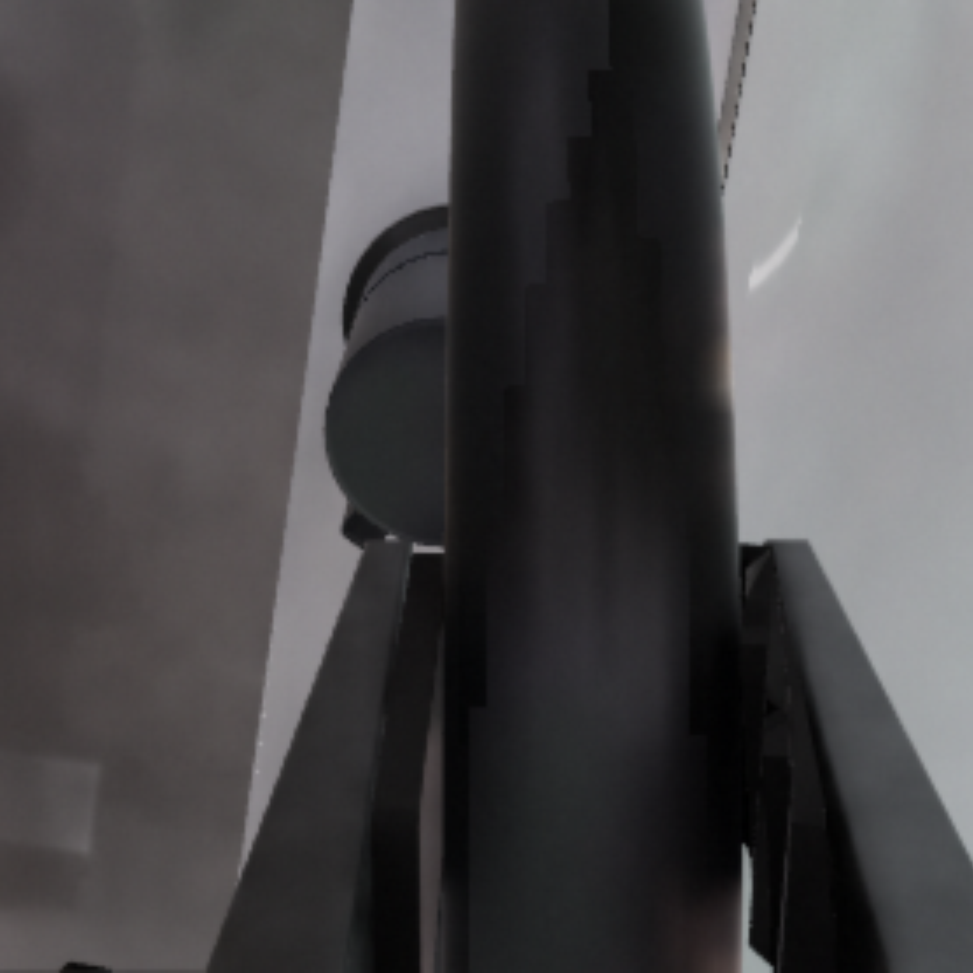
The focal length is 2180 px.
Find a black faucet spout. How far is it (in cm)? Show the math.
Position in the image: (547, 638)
Endpoints: (444, 351), (730, 351)
Size in the image = 730 - 444 = 286 px
Real size ≈ 2.2 cm
Depth = focal length × real size / size in the image = 2180 × 2.2 / 286 = 16.8 cm
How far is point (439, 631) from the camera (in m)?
0.16
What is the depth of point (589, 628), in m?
0.16
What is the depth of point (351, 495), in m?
0.36
